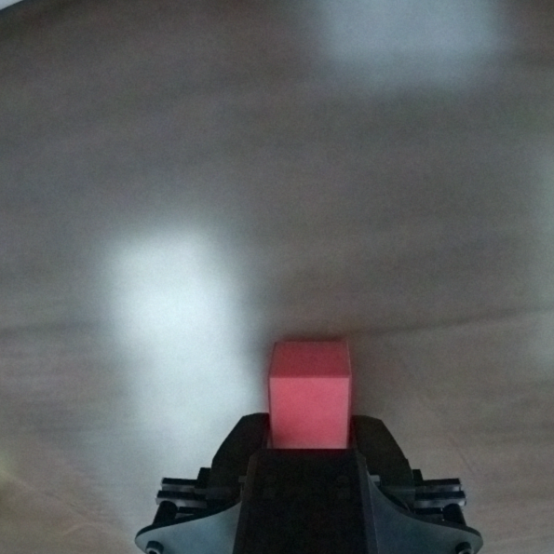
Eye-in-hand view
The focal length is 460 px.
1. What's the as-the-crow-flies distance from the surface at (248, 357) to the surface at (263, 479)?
91 mm
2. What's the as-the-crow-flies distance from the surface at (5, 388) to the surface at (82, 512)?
83 mm
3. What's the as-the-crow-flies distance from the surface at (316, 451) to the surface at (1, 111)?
178 mm
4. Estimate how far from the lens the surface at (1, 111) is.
163 mm
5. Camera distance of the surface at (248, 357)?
185 mm
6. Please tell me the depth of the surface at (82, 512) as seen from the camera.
220 mm
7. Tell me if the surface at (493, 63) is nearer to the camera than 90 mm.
no
